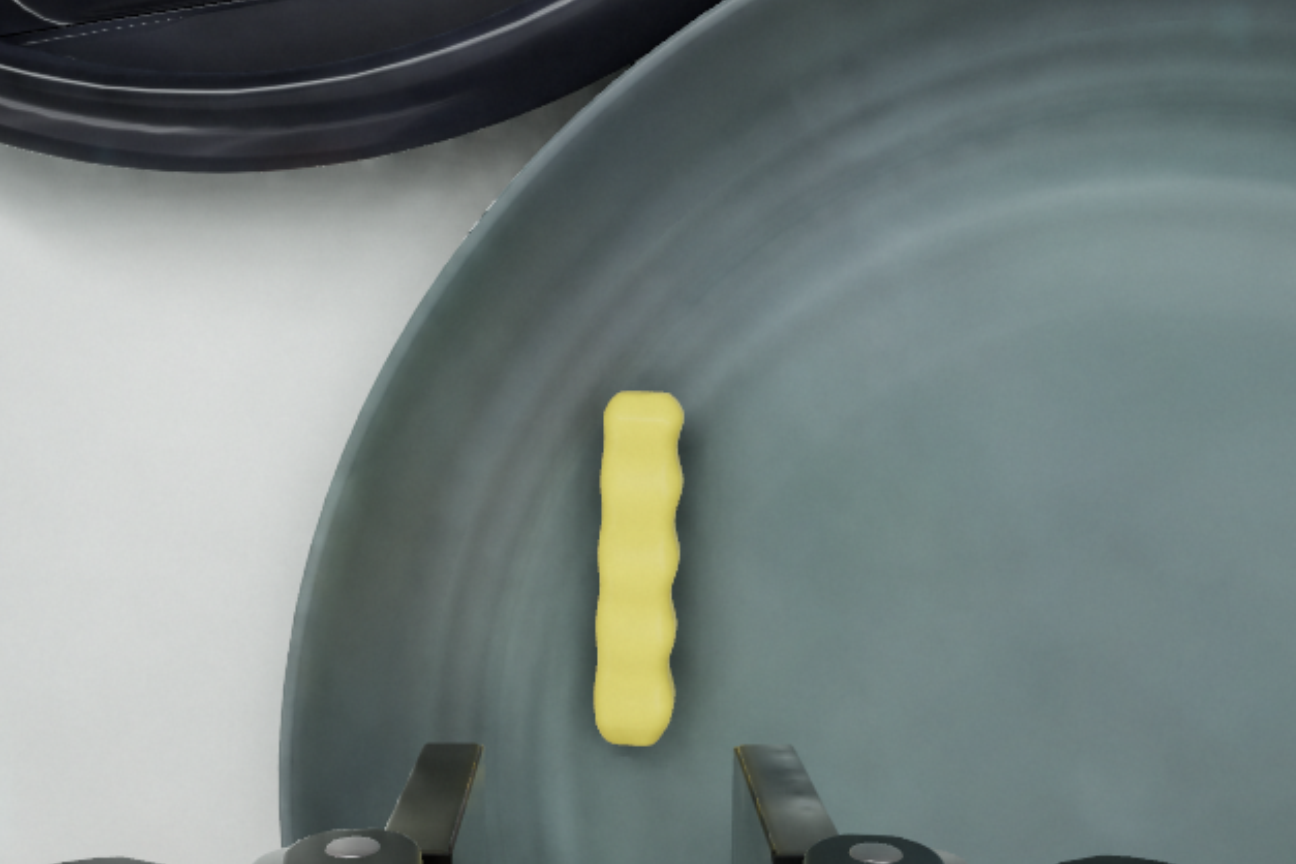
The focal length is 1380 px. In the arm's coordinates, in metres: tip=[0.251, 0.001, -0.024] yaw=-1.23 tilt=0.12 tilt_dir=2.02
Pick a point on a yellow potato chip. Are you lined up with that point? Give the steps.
Yellow potato chip: at (631, 627)
Going straight down, the gripper lands at: (641, 724)
Gap right in the image ≈ -0.001 m
Gap up in the image ≈ 0.014 m
Image right, in the arm's axes = (cos(yaw), sin(yaw)) = (cos(-1.23), sin(-1.23)) = (0.334, -0.942)
Image up, in the arm's axes = (-sin(yaw), cos(yaw)) = (0.942, 0.334)
Move = gap right × image right + gap up × image up = -0.001 × (0.334, -0.942) + 0.014 × (0.942, 0.334) = (0.013, 0.006) m
Goal = tip + move = (0.251, 0.001) + (0.013, 0.006) = (0.264, 0.007) m
Distance to move = √(0.013² + 0.006²) = 0.014 m
Lined up (within 0.02 m)? 0.014 < 0.02, so yes
